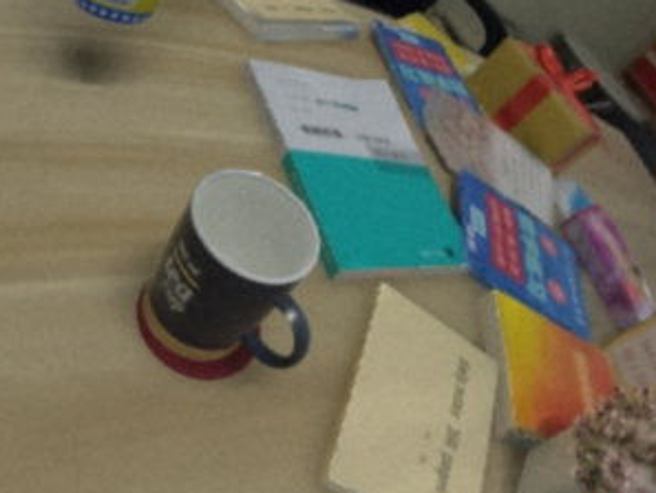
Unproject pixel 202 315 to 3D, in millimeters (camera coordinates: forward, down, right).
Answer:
(297, 38, -71)

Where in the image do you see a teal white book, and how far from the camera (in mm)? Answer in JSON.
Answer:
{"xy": [396, 213], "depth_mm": 527}

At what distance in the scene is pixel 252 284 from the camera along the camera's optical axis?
27.3cm

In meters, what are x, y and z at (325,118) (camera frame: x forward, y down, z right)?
(0.559, -0.134, -0.001)

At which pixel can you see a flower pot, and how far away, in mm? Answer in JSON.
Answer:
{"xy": [637, 465], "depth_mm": 327}

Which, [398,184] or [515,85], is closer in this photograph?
[398,184]

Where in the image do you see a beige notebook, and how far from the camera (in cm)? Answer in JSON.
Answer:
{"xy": [396, 443], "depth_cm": 37.2}

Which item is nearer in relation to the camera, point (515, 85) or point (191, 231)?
point (191, 231)

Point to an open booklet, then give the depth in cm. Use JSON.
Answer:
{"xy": [458, 144], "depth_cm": 69.6}

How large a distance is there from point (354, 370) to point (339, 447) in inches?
2.76

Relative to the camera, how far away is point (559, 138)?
774mm

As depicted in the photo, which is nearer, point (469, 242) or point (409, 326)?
point (409, 326)

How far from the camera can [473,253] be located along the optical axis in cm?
54.9

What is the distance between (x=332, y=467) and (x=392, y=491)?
0.051 meters

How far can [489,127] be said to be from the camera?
0.775m

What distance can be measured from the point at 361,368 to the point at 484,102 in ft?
2.033

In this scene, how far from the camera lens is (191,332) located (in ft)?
1.027

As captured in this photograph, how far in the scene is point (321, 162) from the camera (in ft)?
1.670

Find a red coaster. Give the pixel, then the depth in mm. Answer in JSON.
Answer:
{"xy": [202, 370], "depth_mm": 337}

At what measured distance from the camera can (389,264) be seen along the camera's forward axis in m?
0.477

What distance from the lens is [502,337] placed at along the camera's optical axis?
50.2 centimetres

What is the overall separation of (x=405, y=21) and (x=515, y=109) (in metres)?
0.245

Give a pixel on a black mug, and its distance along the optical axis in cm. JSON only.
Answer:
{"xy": [199, 292], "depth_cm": 28.6}
